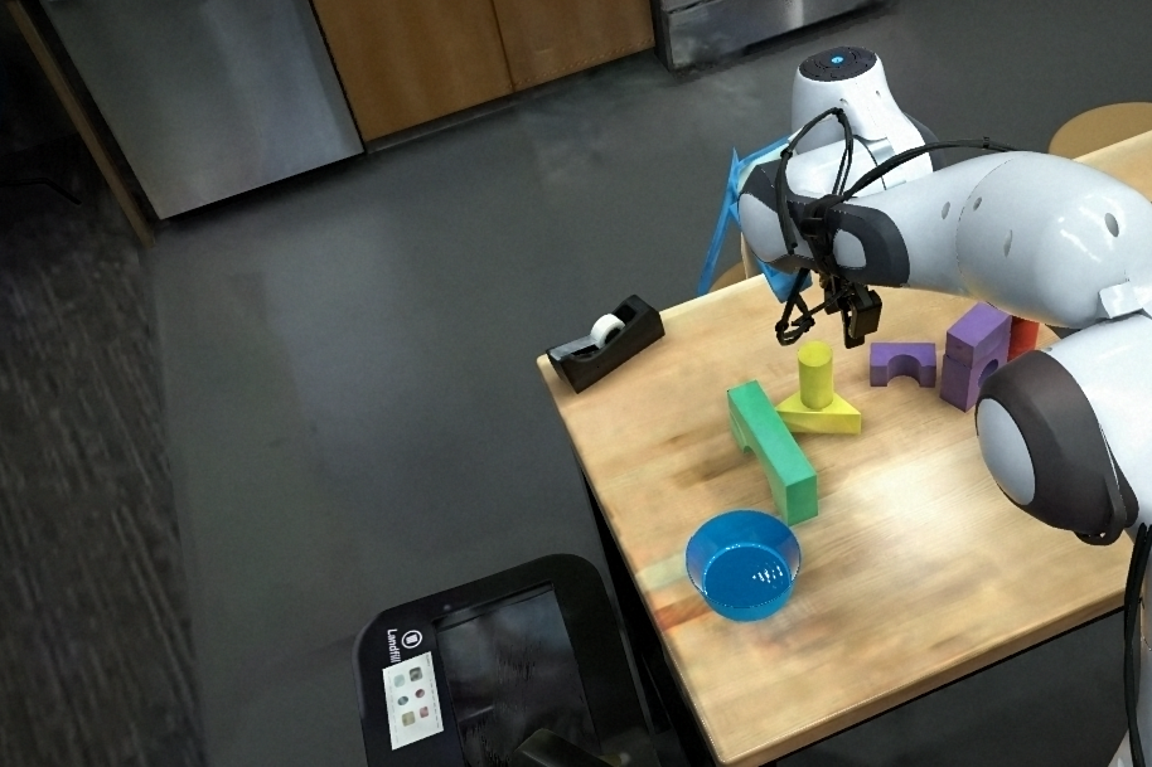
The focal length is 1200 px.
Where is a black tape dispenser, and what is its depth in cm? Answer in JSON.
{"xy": [623, 336], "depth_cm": 149.1}
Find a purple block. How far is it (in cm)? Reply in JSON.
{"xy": [982, 320], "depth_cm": 133.6}
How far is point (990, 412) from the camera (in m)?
0.714
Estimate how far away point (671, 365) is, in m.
1.505
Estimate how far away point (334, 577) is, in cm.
256.2
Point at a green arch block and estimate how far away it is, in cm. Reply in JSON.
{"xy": [798, 474], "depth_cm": 127.2}
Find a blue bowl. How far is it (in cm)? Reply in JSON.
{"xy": [749, 586], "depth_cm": 127.0}
